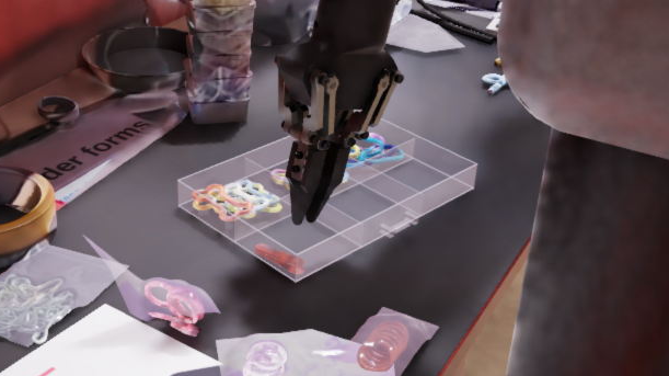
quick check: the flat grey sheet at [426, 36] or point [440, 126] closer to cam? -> Point [440, 126]
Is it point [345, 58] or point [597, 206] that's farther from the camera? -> Point [345, 58]
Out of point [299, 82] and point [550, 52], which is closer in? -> Point [550, 52]
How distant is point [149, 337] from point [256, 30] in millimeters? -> 504 millimeters
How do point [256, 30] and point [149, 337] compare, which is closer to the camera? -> Point [149, 337]
